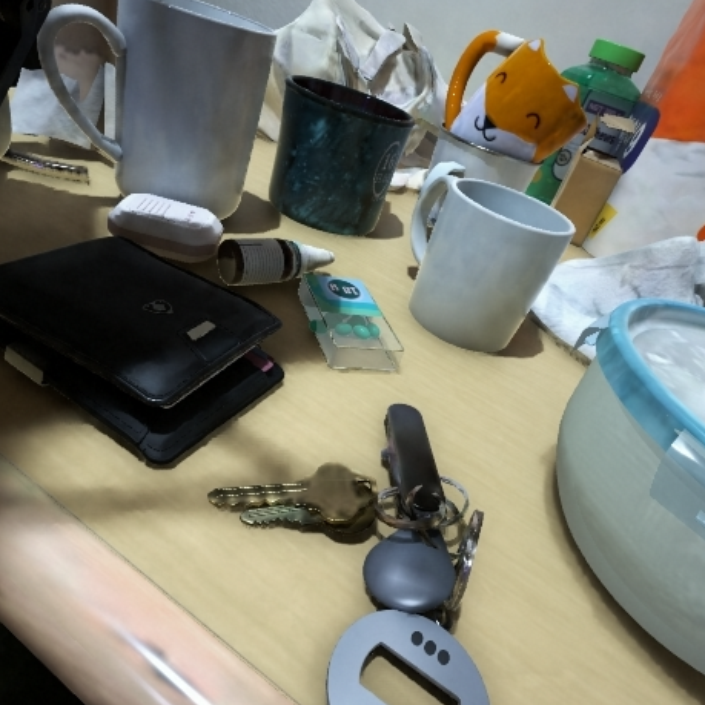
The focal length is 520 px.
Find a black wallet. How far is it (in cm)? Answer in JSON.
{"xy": [125, 346], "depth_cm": 19.0}
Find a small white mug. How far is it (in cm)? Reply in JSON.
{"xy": [506, 255], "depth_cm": 28.3}
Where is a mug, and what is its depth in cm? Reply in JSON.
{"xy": [320, 160], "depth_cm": 37.7}
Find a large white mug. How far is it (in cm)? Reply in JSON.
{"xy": [206, 112], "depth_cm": 30.0}
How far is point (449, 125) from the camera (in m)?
0.458
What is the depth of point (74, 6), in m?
0.269
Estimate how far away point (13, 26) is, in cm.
22.8
